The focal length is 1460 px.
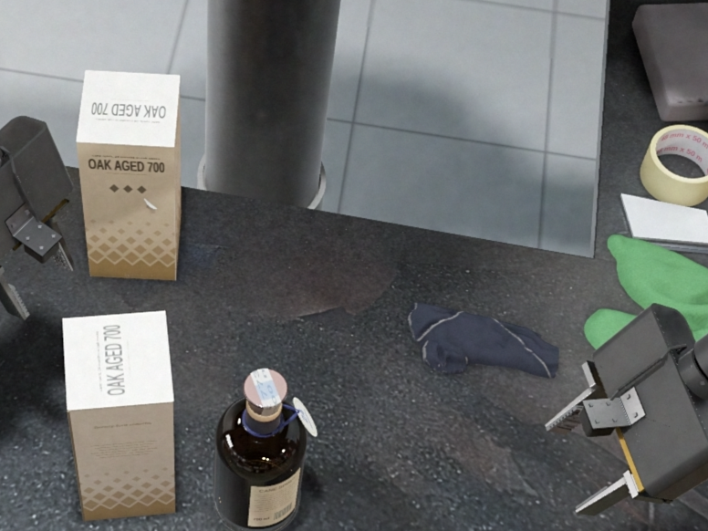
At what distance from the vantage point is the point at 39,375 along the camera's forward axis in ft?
5.36

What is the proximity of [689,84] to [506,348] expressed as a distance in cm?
47.5

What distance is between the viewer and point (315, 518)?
1568 millimetres

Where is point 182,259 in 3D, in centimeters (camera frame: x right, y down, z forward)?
(-20.6, -0.7, 174.1)

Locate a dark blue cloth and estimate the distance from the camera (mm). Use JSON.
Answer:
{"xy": [444, 342], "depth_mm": 1689}

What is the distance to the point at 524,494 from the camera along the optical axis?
5.276 ft

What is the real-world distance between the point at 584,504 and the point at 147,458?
44.4cm

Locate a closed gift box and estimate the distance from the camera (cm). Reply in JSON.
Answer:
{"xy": [106, 451], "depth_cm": 141.6}

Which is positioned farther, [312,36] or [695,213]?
[695,213]

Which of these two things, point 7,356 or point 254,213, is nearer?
point 7,356

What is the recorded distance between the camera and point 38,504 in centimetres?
154.6

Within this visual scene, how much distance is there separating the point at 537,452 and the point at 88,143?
60.0 centimetres

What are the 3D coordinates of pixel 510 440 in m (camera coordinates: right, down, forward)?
(0.175, 0.196, 1.645)

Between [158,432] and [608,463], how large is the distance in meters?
0.53

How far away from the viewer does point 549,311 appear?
5.737 feet

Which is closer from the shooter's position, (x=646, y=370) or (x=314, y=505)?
(x=646, y=370)

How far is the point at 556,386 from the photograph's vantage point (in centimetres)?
169.1

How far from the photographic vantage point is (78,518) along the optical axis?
60.66 inches

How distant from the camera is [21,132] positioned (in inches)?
51.00
